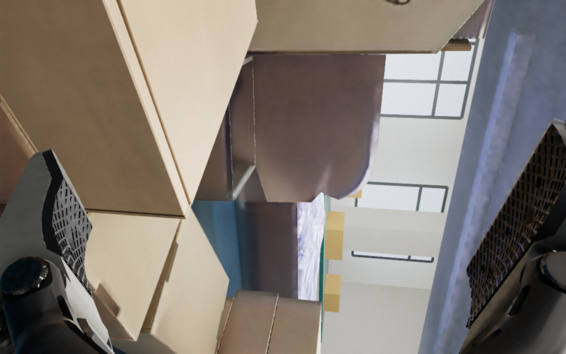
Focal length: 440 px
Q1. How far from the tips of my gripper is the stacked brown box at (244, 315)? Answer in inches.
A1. 17.7

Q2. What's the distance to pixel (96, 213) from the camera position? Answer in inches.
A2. 9.3

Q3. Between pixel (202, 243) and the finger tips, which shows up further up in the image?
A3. the finger tips

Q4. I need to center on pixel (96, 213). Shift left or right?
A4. left

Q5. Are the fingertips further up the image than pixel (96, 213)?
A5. yes

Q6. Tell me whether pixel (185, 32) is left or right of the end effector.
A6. left

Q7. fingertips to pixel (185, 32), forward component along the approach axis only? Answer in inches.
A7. 2.9

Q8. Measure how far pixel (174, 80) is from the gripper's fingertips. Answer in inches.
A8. 2.8

